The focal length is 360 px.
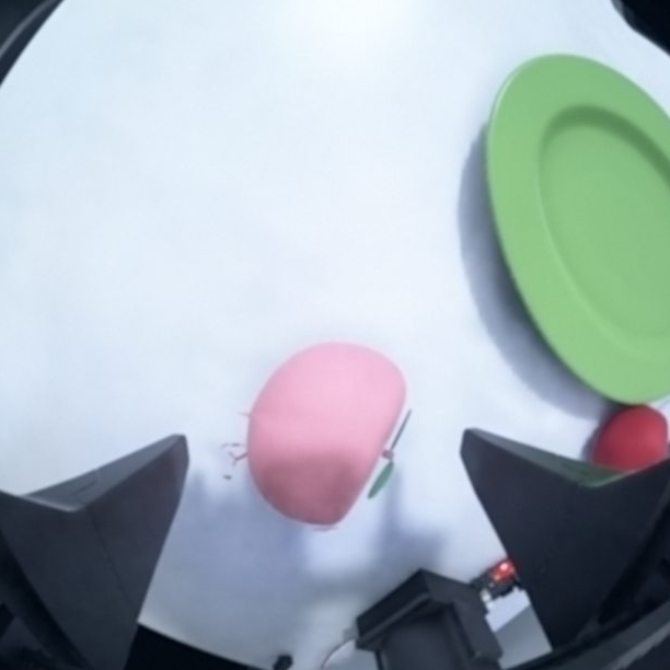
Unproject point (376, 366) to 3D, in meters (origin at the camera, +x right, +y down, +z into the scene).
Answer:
(0.012, 0.009, 0.109)

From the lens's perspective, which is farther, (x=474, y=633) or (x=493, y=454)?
(x=474, y=633)

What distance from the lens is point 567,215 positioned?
5.40 inches

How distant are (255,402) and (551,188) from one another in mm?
151

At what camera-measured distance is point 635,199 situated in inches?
5.53

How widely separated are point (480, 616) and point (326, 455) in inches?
6.62

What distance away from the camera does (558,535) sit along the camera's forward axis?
0.06 metres

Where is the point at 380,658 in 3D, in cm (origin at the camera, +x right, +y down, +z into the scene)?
(3.2, 19.8, 15.9)

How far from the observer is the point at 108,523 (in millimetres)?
55

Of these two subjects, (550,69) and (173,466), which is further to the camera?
(550,69)

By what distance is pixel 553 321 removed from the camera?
0.437 ft

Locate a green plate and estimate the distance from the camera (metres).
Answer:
[603, 209], 0.139 metres

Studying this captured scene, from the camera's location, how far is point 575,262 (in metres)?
0.14

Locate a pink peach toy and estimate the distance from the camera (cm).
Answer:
(336, 450), 9.3 cm

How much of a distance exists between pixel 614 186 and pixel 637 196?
0.02m

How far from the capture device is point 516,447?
8.6 centimetres

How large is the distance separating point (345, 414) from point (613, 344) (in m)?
0.15

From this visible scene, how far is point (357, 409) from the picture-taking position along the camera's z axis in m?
0.10

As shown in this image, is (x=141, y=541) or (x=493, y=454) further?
(x=493, y=454)
